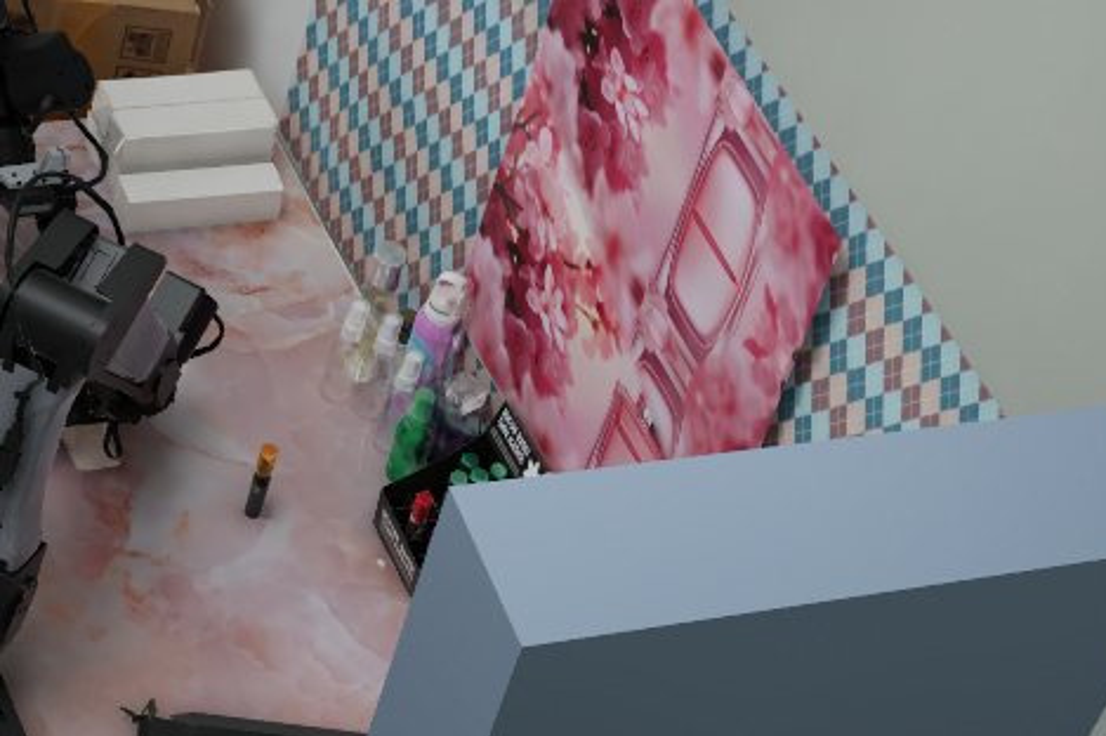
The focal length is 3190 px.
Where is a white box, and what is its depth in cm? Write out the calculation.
Location: (225, 130)
Edges: (106, 138), (278, 124)
Size in the image = sqrt((278 - 106)^2 + (138 - 124)^2) = 173 px
Actual size: about 17.1 cm
Distance from the camera = focal length * actual size / size in the image = 3190 * 17.1 / 173 = 315.3 cm
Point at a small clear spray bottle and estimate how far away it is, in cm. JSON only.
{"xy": [385, 362], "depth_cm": 305.3}
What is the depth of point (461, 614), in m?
1.802
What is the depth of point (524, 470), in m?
2.930
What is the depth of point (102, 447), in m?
2.970
